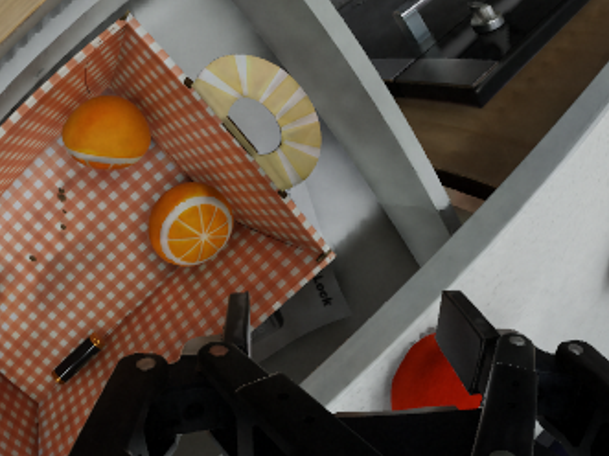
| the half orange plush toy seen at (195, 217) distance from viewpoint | 28.8cm. |
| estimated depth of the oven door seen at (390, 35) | 61.6cm. |
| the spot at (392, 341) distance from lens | 25.0cm. |
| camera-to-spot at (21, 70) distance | 18.9cm. |
